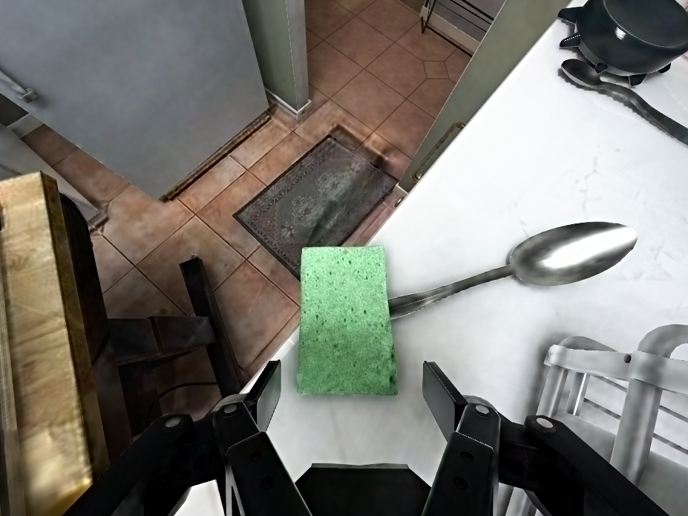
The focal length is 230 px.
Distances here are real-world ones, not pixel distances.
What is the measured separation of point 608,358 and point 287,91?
4.984 feet

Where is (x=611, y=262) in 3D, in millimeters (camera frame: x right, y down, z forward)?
(214, 3, 190)

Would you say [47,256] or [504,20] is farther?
[504,20]

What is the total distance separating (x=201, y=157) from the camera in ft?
3.577

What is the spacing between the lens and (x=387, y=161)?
1.326m

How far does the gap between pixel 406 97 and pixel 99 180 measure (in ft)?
5.820

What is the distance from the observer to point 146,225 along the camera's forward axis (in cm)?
108.9

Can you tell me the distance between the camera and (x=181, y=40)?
742mm

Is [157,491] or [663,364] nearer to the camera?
[157,491]

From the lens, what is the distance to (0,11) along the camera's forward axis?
0.464 m

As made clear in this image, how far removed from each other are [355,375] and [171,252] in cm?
124.3

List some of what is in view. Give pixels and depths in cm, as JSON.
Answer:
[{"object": "metal utensil", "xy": [545, 265], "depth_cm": 21.1}, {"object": "black round kitchenware", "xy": [634, 41], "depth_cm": 25.9}, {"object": "dark grey utensil", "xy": [593, 81], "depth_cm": 28.5}, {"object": "metal dish rack", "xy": [646, 368], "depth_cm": 11.8}]

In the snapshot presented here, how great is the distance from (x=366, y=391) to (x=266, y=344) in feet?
3.227

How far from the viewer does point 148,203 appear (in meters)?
1.116

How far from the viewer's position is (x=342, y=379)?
0.160 meters

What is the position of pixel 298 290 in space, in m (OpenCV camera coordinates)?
(-0.224, 0.152, 1.094)

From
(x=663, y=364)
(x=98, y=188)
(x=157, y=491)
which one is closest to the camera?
(x=157, y=491)

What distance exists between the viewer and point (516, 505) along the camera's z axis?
159 mm
